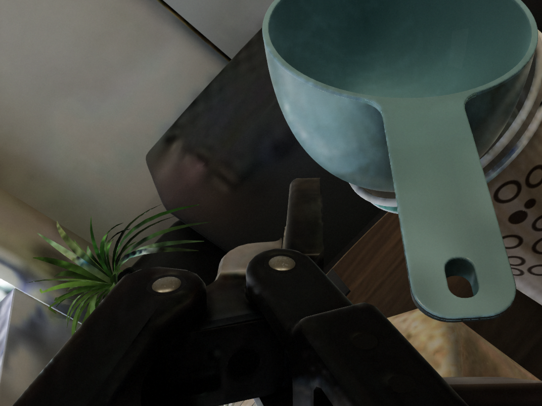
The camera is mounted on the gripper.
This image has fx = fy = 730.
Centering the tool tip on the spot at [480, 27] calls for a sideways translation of 3.3 cm to the right.
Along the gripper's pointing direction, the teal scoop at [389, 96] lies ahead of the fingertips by 12.9 cm.
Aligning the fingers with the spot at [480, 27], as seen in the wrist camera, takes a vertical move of 2.2 cm up.
